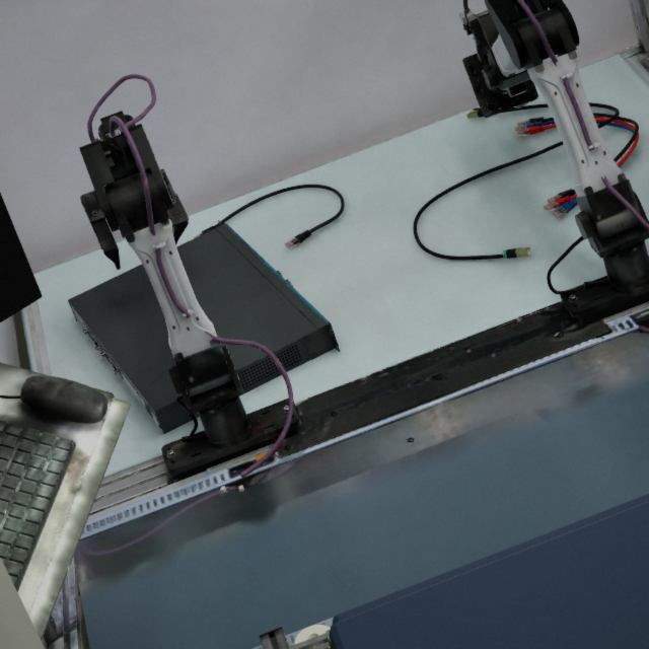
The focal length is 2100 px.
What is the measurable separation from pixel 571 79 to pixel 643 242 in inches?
9.88

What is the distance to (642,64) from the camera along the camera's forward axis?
364.9 cm

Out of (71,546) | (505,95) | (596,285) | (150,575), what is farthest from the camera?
(505,95)

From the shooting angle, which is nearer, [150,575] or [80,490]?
[80,490]

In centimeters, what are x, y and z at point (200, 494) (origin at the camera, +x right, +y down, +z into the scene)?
(-17.2, 23.5, 291.4)

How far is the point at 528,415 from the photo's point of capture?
2.844 m

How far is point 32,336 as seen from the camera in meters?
3.498

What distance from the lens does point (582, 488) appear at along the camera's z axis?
2.678 m

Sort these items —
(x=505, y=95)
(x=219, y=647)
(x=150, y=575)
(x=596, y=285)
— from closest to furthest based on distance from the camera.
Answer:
(x=219, y=647), (x=150, y=575), (x=596, y=285), (x=505, y=95)

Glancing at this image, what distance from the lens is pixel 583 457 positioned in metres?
2.730

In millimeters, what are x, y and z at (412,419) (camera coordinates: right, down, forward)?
(122, 131, 2918)

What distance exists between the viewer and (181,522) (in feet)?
9.435

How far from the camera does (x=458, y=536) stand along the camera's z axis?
105.11 inches

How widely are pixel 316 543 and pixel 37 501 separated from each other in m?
0.513

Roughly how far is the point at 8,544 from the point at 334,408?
79.8 cm

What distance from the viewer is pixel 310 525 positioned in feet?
9.128

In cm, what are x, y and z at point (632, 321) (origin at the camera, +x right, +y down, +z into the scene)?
(43.2, -0.4, 295.2)

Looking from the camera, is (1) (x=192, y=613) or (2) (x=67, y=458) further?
(1) (x=192, y=613)

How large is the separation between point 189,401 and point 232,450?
9.7cm

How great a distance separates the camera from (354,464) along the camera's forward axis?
2.868m

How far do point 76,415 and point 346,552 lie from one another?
0.441 meters

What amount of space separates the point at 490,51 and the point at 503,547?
87.4 cm

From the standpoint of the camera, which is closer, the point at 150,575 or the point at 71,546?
the point at 71,546
